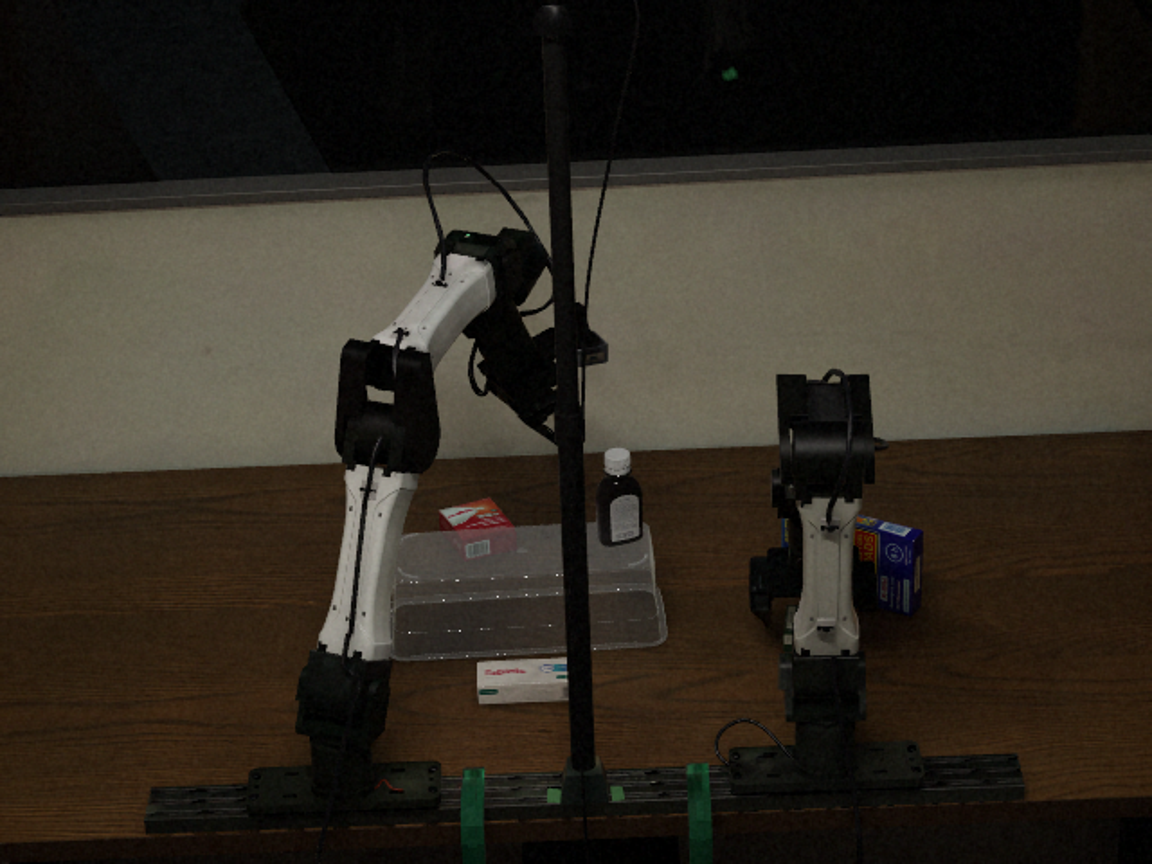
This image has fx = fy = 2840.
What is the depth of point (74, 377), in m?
3.581
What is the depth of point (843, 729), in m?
2.889
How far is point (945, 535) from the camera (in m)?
3.424
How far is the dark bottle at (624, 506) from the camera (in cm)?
327.2
